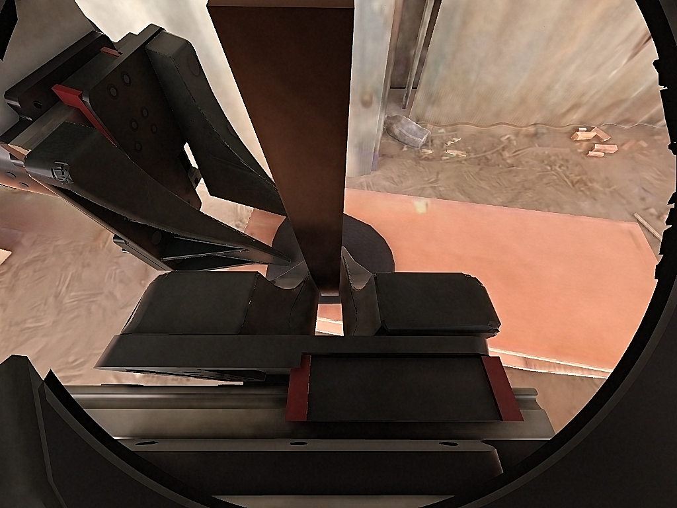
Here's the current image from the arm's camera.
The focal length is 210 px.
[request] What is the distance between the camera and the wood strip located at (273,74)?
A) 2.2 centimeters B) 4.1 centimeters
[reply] A
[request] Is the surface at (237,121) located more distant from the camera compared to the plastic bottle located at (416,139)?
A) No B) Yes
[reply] A
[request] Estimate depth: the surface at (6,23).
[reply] 0.8 centimeters.
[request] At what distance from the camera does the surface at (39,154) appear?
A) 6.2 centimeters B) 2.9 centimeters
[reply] A
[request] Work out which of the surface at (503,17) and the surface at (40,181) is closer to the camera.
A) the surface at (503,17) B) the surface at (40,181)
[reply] B
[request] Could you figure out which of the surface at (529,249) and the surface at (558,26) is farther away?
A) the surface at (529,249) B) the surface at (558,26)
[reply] B
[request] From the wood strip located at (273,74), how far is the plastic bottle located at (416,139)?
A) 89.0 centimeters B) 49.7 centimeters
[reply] B
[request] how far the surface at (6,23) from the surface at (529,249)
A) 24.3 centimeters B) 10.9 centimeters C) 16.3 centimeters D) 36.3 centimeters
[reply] A
